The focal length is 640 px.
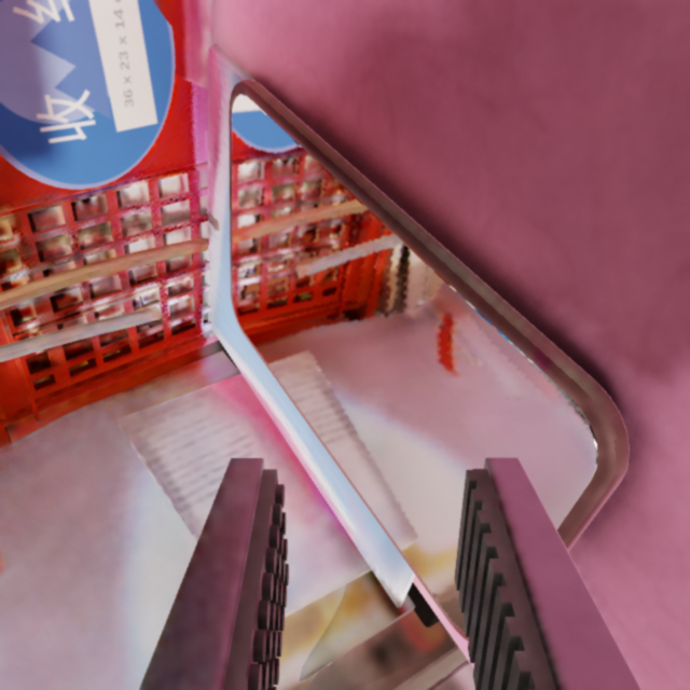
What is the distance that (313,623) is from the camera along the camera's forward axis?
0.286 m

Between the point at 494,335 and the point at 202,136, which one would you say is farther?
the point at 202,136

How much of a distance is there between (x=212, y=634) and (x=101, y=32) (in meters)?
0.235

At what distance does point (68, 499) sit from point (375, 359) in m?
0.191

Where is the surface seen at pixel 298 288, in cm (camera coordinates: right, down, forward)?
(-1.8, -2.1, 24.0)

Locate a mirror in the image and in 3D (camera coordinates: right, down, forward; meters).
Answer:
[358,276], at (0.004, -0.021, 0.200)

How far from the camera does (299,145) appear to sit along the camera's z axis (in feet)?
0.676

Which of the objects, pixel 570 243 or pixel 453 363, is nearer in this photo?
pixel 570 243

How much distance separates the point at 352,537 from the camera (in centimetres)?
29.1

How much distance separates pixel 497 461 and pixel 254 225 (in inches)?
7.36

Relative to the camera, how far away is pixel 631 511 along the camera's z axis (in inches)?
5.87

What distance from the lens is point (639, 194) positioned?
123 millimetres

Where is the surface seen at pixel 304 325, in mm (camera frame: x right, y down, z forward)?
(-16, -8, 245)

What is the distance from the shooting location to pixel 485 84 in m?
0.146

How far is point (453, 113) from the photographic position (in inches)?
6.21

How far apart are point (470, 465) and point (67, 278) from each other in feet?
0.578

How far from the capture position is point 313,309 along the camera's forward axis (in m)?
0.235

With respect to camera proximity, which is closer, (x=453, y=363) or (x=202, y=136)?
(x=453, y=363)
